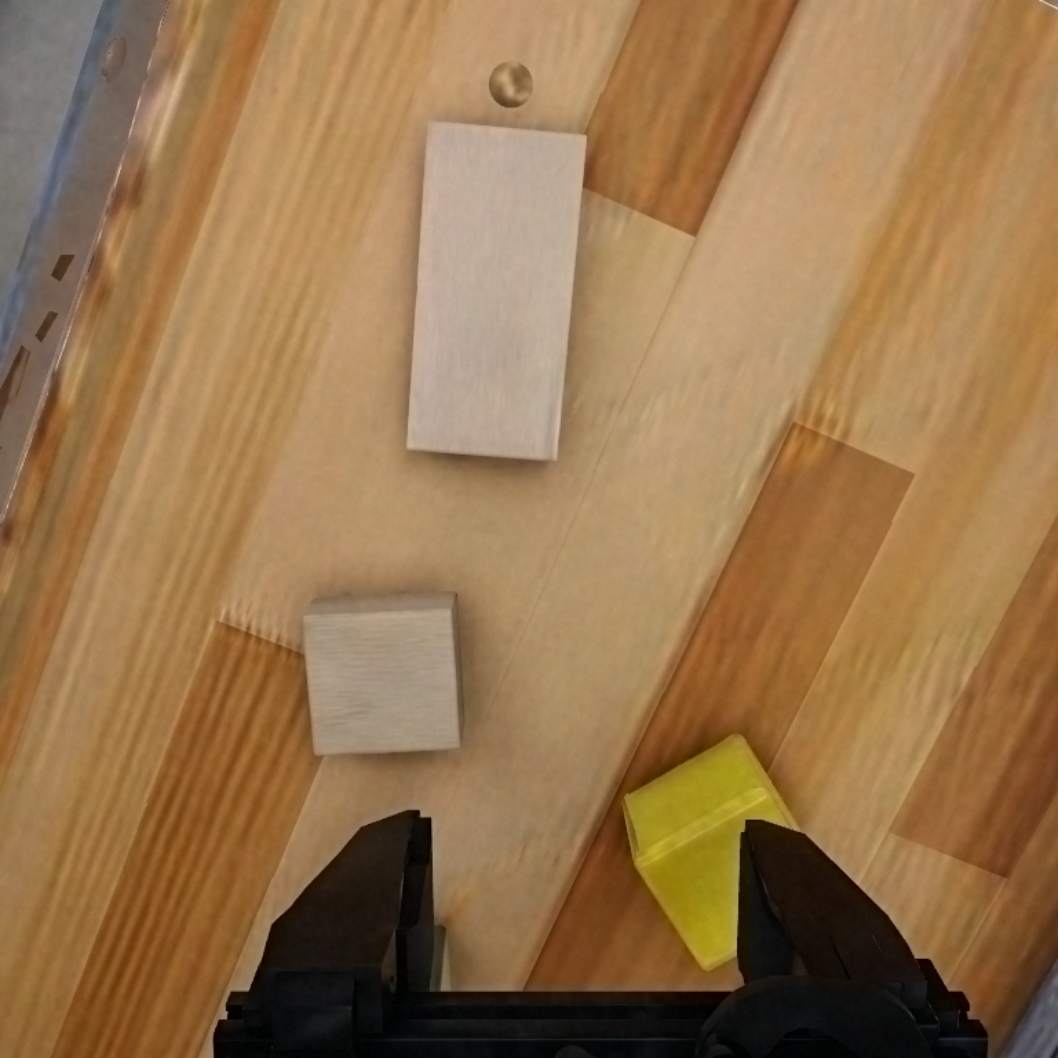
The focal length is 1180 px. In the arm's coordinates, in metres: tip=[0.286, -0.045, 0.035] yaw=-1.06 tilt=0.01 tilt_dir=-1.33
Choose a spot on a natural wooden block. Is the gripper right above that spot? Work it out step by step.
Natural wooden block: at (412, 667)
Spot straight below the gripper: (569, 742)
Gap right in the image ≈ -0.032 m
Gap up in the image ≈ 0.023 m
Image right, in the arm's axes = (cos(yaw), sin(yaw)) = (cos(-1.06), sin(-1.06)) = (0.489, -0.872)
Image up, in the arm's axes = (-sin(yaw), cos(yaw)) = (0.872, 0.489)
Move = gap right · image right + gap up · image up = -0.032 · (0.489, -0.872) + 0.023 · (0.872, 0.489) = (0.004, 0.039) m
New position = tip + move = (0.286, -0.045) + (0.004, 0.039) = (0.290, -0.006) m
Length of the move = √(0.004² + 0.039²) = 0.039 m
Lined up (within 0.02 m)? 0.039 ≥ 0.02, so no
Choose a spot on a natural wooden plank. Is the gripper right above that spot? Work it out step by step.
Natural wooden plank: at (475, 270)
Spot straight below the gripper: (569, 742)
Gap right in the image ≈ -0.019 m
Gap up in the image ≈ 0.100 m
Image right, in the arm's axes = (cos(yaw), sin(yaw)) = (cos(-1.06), sin(-1.06)) = (0.489, -0.872)
Image up, in the arm's axes = (-sin(yaw), cos(yaw)) = (0.872, 0.489)
Move = gap right · image right + gap up · image up = -0.019 · (0.489, -0.872) + 0.100 · (0.872, 0.489) = (0.078, 0.065) m
New position = tip + move = (0.286, -0.045) + (0.078, 0.065) = (0.364, 0.020) m
Length of the move = √(0.078² + 0.065²) = 0.102 m
Lined up (within 0.02 m)? 0.102 ≥ 0.02, so no
